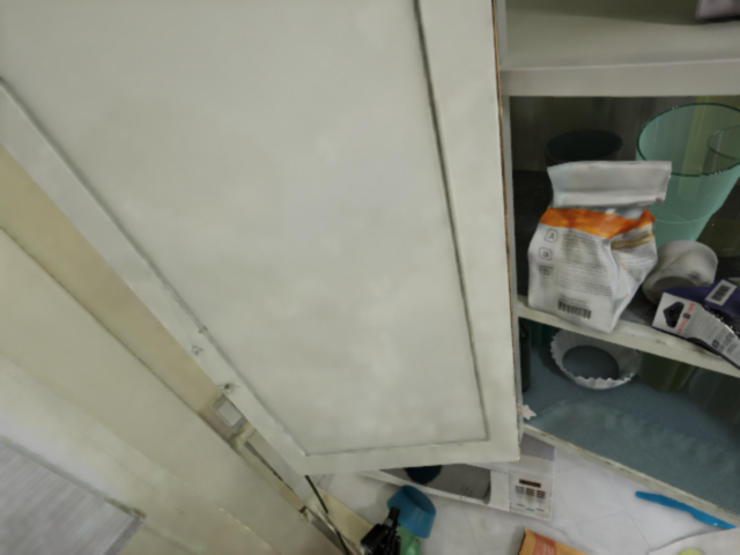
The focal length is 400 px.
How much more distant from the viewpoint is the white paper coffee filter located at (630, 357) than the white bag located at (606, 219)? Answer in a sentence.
From the camera, the white paper coffee filter located at (630, 357) is more distant than the white bag located at (606, 219) by 311 mm.

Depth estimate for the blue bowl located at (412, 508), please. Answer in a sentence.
Relative to the camera, the blue bowl located at (412, 508) sits at a depth of 851 mm.

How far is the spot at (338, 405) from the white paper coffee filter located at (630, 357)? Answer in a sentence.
Taking depth into account, the spot at (338, 405) and the white paper coffee filter located at (630, 357) are 504 mm apart.

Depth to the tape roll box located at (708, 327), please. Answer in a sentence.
The camera is separated from the tape roll box located at (708, 327) by 368 mm.

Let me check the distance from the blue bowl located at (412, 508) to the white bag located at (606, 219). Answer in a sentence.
The blue bowl located at (412, 508) and the white bag located at (606, 219) sit about 734 mm from each other.

